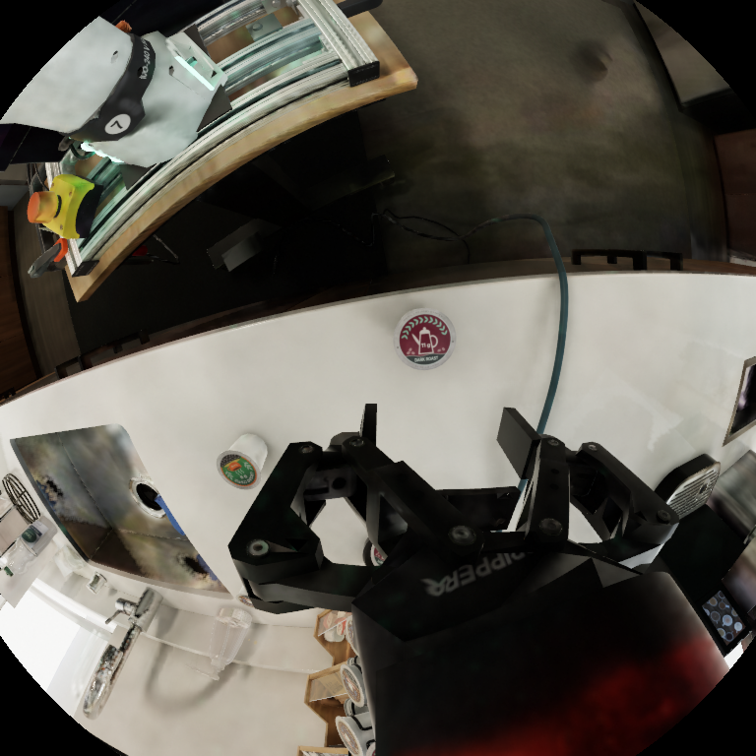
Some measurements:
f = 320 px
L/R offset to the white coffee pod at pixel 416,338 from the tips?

0.1 inches left.

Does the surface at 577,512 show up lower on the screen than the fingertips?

Yes.

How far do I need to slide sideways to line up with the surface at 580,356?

7.4 inches right.

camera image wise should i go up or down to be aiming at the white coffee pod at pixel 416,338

Up.

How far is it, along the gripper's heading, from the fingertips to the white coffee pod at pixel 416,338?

Roughly 3.4 inches.

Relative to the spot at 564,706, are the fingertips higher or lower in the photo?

Higher.

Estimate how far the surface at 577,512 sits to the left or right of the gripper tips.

10.5 inches right.

